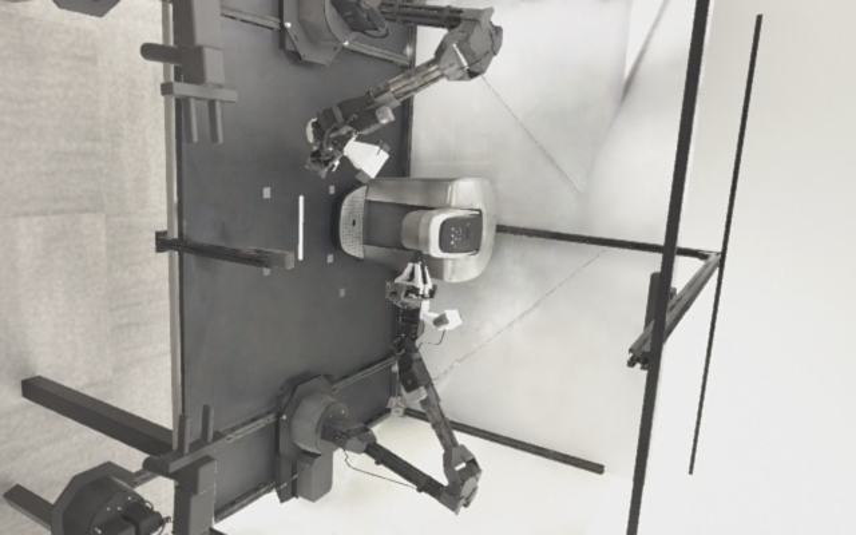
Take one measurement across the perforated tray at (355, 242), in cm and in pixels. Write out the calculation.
True span ≈ 15.6 cm
Edges: (351, 254), (353, 191)
Span in pixels = √((353 − 351)² + (254 − 191)²) = 63 px
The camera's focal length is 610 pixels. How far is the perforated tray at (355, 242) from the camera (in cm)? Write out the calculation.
Distance = focal length × true span ÷ span in pixels = 610 × 15.6 ÷ 63 = 151.0 cm
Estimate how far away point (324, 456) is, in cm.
145.4
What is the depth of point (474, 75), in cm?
110.0
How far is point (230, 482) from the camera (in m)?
1.314
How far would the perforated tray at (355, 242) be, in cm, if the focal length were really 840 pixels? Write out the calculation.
Distance = focal length × true span ÷ span in pixels = 840 × 15.6 ÷ 63 = 208.0 cm
